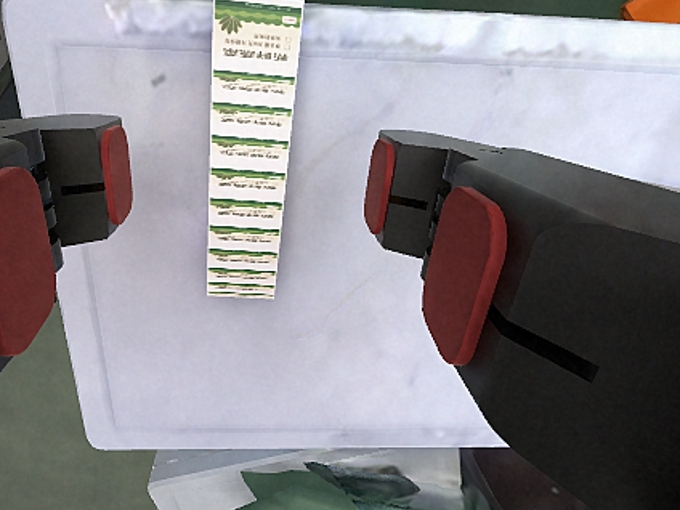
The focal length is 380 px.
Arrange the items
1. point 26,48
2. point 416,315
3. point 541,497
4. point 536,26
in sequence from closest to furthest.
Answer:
point 26,48 < point 536,26 < point 416,315 < point 541,497

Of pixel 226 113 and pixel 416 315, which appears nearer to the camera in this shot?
pixel 226 113

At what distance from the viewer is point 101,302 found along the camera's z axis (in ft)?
0.911

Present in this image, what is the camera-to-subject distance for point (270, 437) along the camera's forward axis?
14.56 inches

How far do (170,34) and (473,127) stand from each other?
21.3cm

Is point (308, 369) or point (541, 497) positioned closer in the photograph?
point (308, 369)

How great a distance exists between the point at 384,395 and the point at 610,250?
35.0 cm

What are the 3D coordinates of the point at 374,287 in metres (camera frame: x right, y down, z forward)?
(0.024, 0.027, 0.325)

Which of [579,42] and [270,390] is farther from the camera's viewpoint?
[270,390]

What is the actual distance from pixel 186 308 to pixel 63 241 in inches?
7.79

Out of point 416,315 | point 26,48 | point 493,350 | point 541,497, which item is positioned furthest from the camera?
point 541,497

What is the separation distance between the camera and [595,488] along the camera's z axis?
6.4 cm

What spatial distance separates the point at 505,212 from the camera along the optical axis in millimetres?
70

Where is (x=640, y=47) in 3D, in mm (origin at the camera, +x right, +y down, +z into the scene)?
(190, -136, 282)

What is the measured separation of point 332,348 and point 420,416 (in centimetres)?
12.7

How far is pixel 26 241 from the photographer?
0.213ft

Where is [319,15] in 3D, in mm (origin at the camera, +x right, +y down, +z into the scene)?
(-15, -148, 227)

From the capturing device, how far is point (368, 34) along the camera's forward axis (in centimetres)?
23.9

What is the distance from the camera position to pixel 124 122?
0.748 ft

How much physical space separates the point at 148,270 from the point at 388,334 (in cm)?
21.3

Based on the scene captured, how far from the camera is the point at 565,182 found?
0.081 m

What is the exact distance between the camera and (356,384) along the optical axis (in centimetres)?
36.7

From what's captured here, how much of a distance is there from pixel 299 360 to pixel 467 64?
0.264 m
